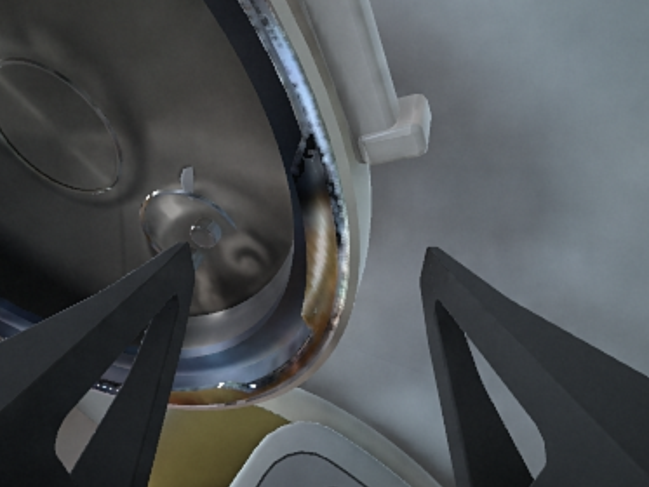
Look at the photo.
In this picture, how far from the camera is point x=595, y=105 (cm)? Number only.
11.8
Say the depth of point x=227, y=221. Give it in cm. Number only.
16.2
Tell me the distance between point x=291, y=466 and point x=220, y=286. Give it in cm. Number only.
9.2
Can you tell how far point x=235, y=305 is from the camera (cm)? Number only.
19.4
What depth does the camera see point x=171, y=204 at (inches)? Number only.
6.5
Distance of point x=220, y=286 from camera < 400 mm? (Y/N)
Y
